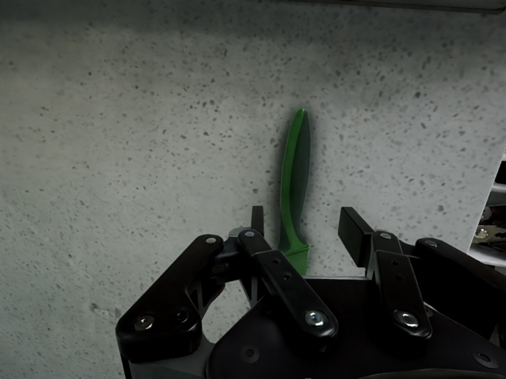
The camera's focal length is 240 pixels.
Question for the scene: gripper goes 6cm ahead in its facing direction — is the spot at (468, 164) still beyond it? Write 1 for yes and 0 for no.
0

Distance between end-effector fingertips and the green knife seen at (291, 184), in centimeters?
3cm

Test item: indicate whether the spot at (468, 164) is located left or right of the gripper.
Right

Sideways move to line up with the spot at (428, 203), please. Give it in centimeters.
Right by 10cm

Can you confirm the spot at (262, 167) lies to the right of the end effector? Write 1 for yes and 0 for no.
0

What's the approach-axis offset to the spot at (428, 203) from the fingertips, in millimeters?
27mm

